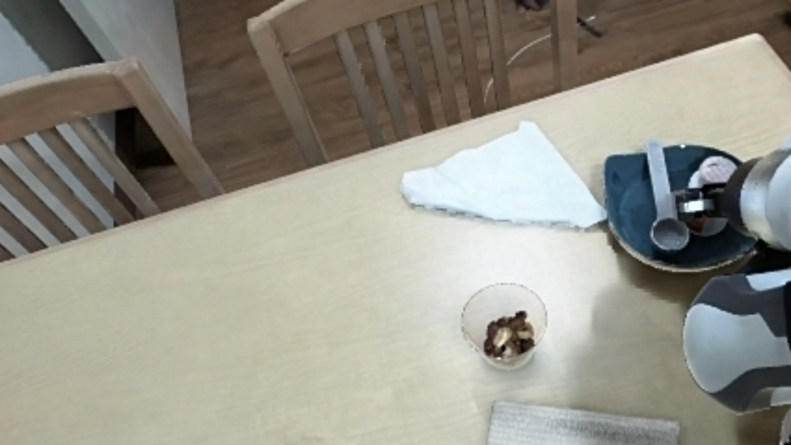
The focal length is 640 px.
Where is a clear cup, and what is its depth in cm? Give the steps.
Location: (496, 296)
Edges: (479, 351), (532, 292)
Apparent size = √((532 − 479)² + (351 − 292)²) = 79 px
Real size ≈ 8.9 cm
Depth = focal length × real size / apparent size = 640 × 8.9 / 79 = 72.1 cm
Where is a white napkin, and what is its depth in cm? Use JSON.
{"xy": [527, 172], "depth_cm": 82.6}
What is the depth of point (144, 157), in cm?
204.5
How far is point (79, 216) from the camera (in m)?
1.027
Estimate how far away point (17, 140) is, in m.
0.917
